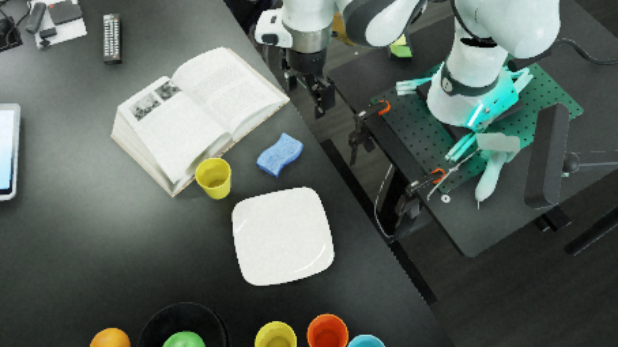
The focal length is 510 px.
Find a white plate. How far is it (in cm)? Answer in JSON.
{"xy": [266, 226], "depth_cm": 115.5}
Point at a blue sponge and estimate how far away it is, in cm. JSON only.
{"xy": [270, 157], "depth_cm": 122.7}
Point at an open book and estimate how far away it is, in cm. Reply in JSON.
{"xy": [191, 129], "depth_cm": 120.1}
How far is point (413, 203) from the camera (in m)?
1.23
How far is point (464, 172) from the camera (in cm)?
119.4
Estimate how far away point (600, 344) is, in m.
1.73
